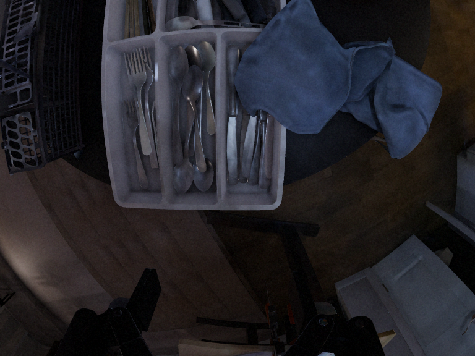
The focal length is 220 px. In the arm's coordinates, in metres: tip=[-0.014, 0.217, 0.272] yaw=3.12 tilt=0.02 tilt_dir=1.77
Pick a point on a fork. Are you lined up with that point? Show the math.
Fork: at (135, 90)
Going straight down, the gripper lands at: (231, 169)
Error right in the image: about -0.160 m
Error up in the image: about 0.141 m
Image right, in the arm's axes = (cos(yaw), sin(yaw)) = (cos(3.12), sin(3.12)) = (-1.000, 0.022)
Image up, in the arm's axes = (-sin(yaw), cos(yaw)) = (-0.022, -1.000)
Move = error right * image right + error up * image up = -0.160 * (-1.000, 0.022) + 0.141 * (-0.022, -1.000) = (0.157, -0.145) m
New position = tip + move = (-0.014, 0.217) + (0.157, -0.145) = (0.143, 0.072) m
Length of the move = sqrt(0.157^2 + (-0.145)^2) = 0.214 m
Lined up (within 0.02 m)? 0.214 >= 0.02, so no
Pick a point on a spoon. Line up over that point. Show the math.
Spoon: at (177, 61)
Going straight down, the gripper lands at: (231, 169)
Error right in the image: about -0.084 m
Error up in the image: about 0.181 m
Image right, in the arm's axes = (cos(yaw), sin(yaw)) = (cos(3.12), sin(3.12)) = (-1.000, 0.022)
Image up, in the arm's axes = (-sin(yaw), cos(yaw)) = (-0.022, -1.000)
Move = error right * image right + error up * image up = -0.084 * (-1.000, 0.022) + 0.181 * (-0.022, -1.000) = (0.080, -0.183) m
New position = tip + move = (-0.014, 0.217) + (0.080, -0.183) = (0.066, 0.034) m
Length of the move = sqrt(0.080^2 + (-0.183)^2) = 0.200 m
Lined up before moving (within 0.02 m)? 0.200 >= 0.02, so no
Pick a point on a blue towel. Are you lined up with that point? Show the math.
Blue towel: at (271, 78)
Going straight down, the gripper lands at: (231, 169)
Error right in the image: about 0.057 m
Error up in the image: about 0.145 m
Image right, in the arm's axes = (cos(yaw), sin(yaw)) = (cos(3.12), sin(3.12)) = (-1.000, 0.022)
Image up, in the arm's axes = (-sin(yaw), cos(yaw)) = (-0.022, -1.000)
Move = error right * image right + error up * image up = 0.057 * (-1.000, 0.022) + 0.145 * (-0.022, -1.000) = (-0.060, -0.144) m
New position = tip + move = (-0.014, 0.217) + (-0.060, -0.144) = (-0.074, 0.073) m
Length of the move = sqrt((-0.060)^2 + (-0.144)^2) = 0.156 m
Lined up (within 0.02 m)? 0.156 >= 0.02, so no
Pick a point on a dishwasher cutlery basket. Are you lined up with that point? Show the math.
Dishwasher cutlery basket: at (8, 122)
Going straight down, the gripper lands at: (231, 169)
Error right in the image: about -0.352 m
Error up in the image: about 0.123 m
Image right, in the arm's axes = (cos(yaw), sin(yaw)) = (cos(3.12), sin(3.12)) = (-1.000, 0.022)
Image up, in the arm's axes = (-sin(yaw), cos(yaw)) = (-0.022, -1.000)
Move = error right * image right + error up * image up = -0.352 * (-1.000, 0.022) + 0.123 * (-0.022, -1.000) = (0.349, -0.131) m
New position = tip + move = (-0.014, 0.217) + (0.349, -0.131) = (0.335, 0.086) m
Length of the move = sqrt(0.349^2 + (-0.131)^2) = 0.373 m
Lined up (within 0.02 m)? 0.373 >= 0.02, so no
